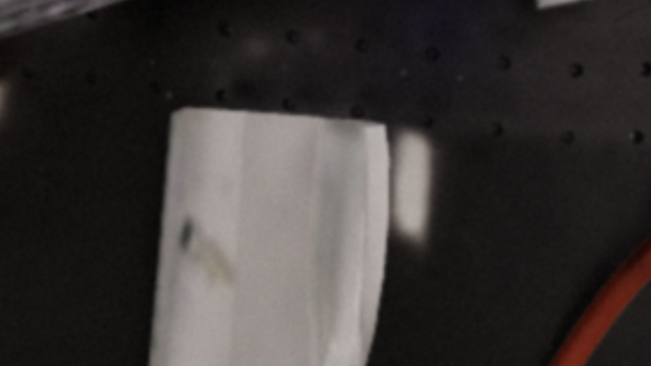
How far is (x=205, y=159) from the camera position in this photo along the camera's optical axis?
28.0cm

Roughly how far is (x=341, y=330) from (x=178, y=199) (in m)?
0.17

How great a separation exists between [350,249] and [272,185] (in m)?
0.11

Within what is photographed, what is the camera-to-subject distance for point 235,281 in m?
0.27

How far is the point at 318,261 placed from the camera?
0.17 metres

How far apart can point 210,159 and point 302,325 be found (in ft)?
0.27

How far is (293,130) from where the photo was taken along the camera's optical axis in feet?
0.77

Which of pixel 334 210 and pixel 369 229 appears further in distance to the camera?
pixel 334 210

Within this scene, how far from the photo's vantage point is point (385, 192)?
0.443ft

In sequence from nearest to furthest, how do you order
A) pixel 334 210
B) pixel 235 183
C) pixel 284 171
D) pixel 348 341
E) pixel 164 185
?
pixel 348 341 < pixel 334 210 < pixel 284 171 < pixel 235 183 < pixel 164 185

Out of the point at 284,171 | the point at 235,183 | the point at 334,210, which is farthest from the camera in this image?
the point at 235,183

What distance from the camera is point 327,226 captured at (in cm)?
16.0

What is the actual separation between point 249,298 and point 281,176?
0.161 feet

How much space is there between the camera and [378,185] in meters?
0.13

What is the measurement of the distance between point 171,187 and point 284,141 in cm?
7.6

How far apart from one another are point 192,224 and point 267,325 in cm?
6.0

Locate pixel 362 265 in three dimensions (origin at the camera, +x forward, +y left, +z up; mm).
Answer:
(135, -7, -16)

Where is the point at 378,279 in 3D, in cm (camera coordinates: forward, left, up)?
(13.5, -1.0, -1.8)

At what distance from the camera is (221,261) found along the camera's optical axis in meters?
0.27

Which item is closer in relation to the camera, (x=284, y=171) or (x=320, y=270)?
(x=320, y=270)

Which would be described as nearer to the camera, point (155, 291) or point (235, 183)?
point (235, 183)

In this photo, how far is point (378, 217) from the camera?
0.13 m

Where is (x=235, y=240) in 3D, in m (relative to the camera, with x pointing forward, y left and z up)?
(0.268, 0.033, -0.021)
